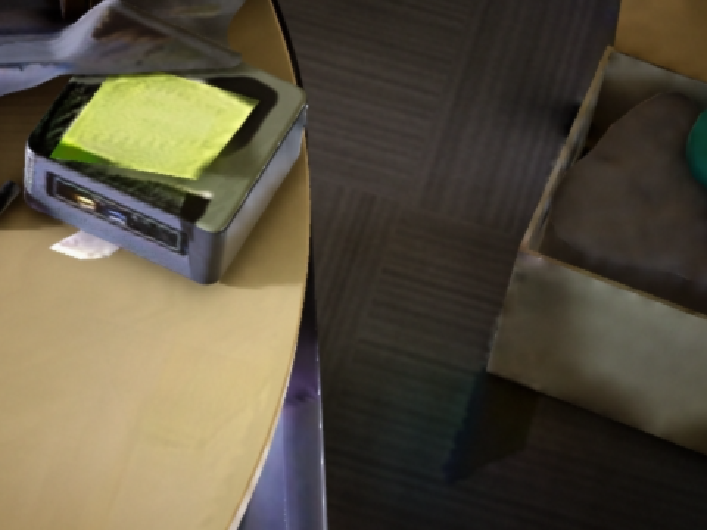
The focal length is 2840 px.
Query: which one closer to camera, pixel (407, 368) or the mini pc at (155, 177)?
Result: mini pc at (155, 177)
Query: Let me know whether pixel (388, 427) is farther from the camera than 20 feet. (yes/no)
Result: no
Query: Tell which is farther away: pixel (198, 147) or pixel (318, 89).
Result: pixel (318, 89)
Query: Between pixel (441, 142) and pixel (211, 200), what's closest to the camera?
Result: pixel (211, 200)
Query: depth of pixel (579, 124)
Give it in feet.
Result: 7.6
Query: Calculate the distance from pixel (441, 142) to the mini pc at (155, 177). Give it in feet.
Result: 3.5
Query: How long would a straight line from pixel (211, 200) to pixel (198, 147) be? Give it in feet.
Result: 0.1
